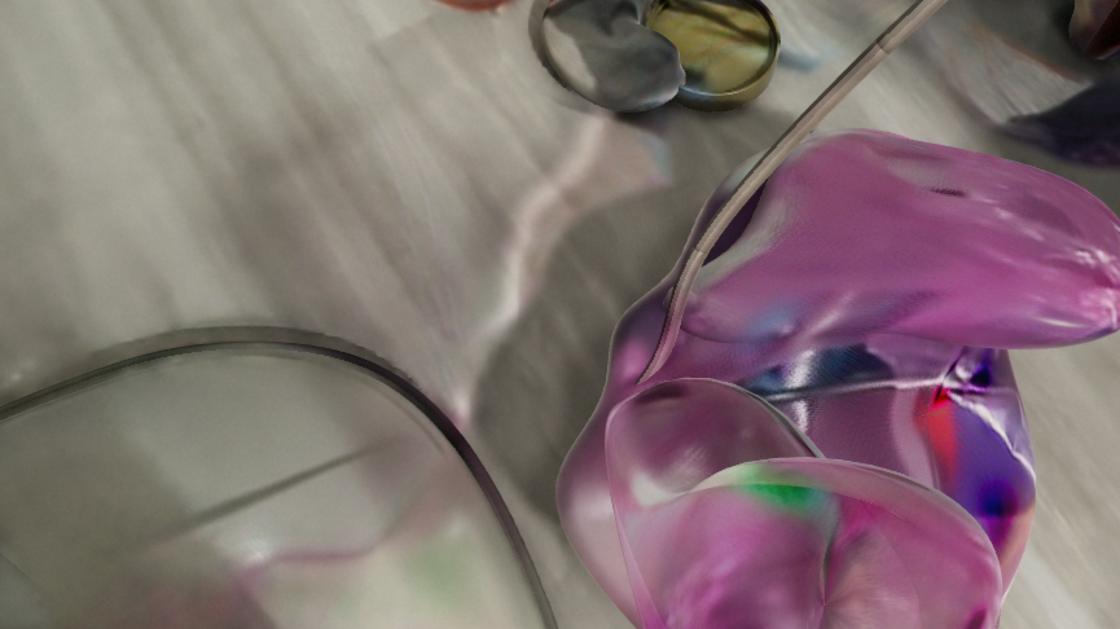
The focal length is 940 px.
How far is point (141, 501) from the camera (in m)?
0.370
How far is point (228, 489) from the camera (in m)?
0.371
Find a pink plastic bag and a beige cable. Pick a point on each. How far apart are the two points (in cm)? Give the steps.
Pink plastic bag: at (865, 382), depth ≈ 33.5 cm
Beige cable: at (676, 308), depth ≈ 34.5 cm
Offset across the image ≈ 7.2 cm
Depth offset = 34.5 − 33.5 = 1.0 cm
Total distance = √(offset across the image² + depth offset²) = √(7.2² + 1.0²) = 7.3 cm
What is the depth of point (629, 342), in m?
0.366
